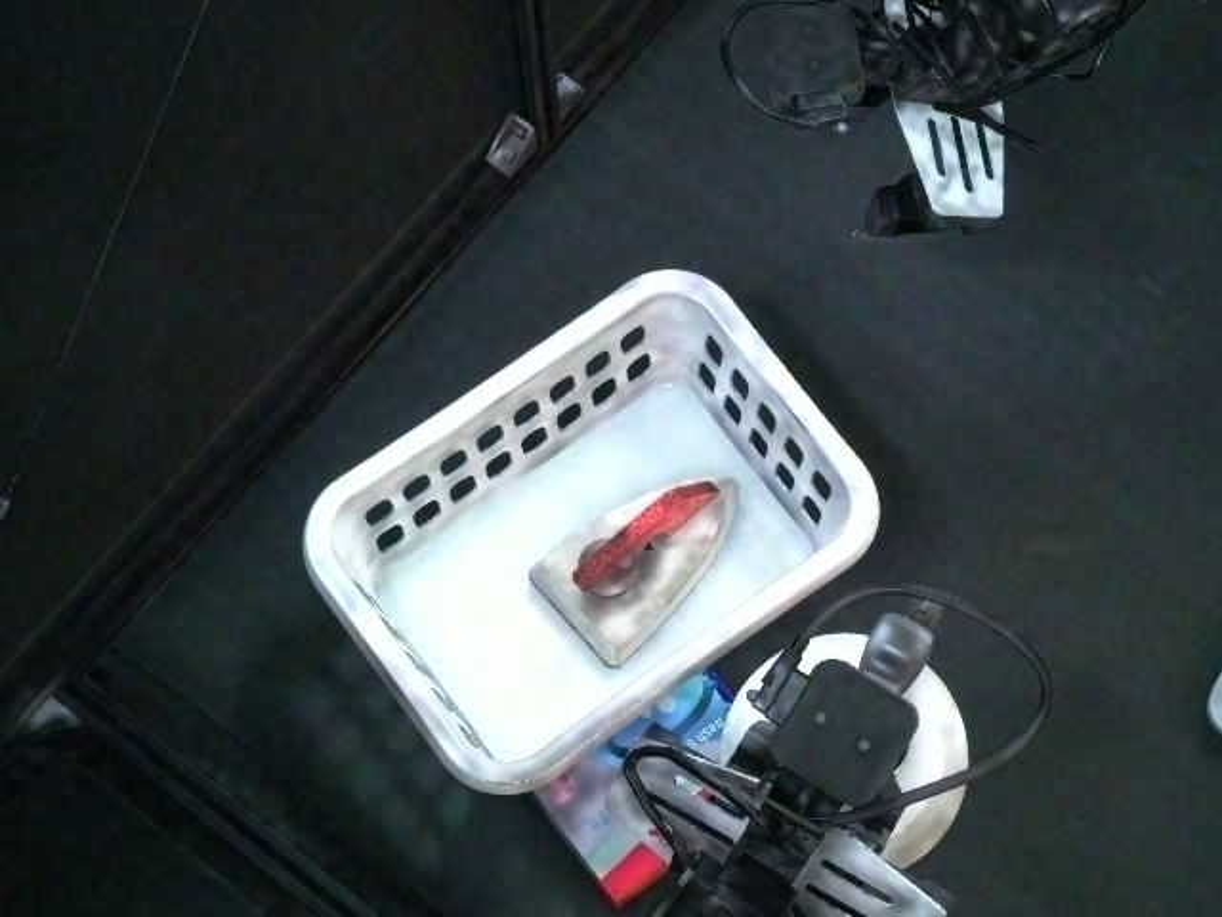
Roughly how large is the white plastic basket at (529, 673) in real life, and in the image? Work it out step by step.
Real size: about 27.6 cm
Edges: (380, 675), (794, 378)
Size in pixels = sqrt((794 - 380)^2 + (675 - 378)^2) = 510 px
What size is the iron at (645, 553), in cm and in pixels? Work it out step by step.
Real size: about 12.5 cm
Edges: (568, 624), (730, 477)
Size in pixels = sqrt((730 - 568)^2 + (624 - 477)^2) = 219 px
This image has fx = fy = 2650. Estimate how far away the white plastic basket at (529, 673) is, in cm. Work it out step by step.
Distance from the camera = focal length * real size / size in pixels = 2650 * 27.6 / 510 = 143.4 cm
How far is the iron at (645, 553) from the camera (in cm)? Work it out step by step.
Distance from the camera = focal length * real size / size in pixels = 2650 * 12.5 / 219 = 151.3 cm
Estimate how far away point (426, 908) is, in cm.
146.5
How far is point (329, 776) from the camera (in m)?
1.486
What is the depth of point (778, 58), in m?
1.334
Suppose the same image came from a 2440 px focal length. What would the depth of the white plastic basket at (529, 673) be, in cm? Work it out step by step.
Distance from the camera = focal length * real size / size in pixels = 2440 * 27.6 / 510 = 132.0 cm
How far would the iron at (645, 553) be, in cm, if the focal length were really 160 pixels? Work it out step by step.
Distance from the camera = focal length * real size / size in pixels = 160 * 12.5 / 219 = 9.1 cm
